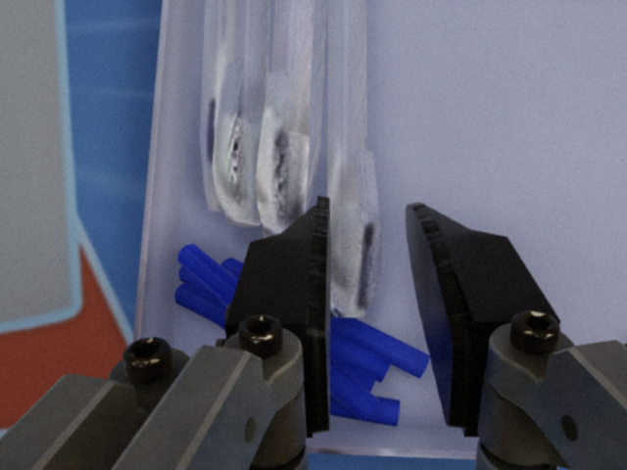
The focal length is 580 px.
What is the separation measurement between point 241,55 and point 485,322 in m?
0.099

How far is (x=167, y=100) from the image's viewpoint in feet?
0.466

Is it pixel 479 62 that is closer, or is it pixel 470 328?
pixel 470 328

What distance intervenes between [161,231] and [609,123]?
0.117 metres

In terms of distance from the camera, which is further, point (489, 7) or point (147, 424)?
point (489, 7)

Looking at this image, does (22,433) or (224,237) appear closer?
(22,433)

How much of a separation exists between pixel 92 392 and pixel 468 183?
0.381 feet

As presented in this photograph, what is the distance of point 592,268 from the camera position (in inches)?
5.65

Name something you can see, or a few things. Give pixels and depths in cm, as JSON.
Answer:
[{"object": "blue stepped cylinder", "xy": [346, 349], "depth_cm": 13.7}]

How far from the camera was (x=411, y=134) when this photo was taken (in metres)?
0.151

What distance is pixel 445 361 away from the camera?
0.085m

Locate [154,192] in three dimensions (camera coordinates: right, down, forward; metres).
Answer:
(-0.038, -0.010, 0.136)

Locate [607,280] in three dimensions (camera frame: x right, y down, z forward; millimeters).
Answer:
(72, 11, 143)

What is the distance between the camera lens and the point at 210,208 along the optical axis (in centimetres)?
14.3

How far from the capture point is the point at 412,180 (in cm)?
14.9

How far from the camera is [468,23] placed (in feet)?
0.513

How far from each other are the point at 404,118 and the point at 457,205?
0.027 metres

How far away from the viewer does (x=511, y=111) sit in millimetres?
151
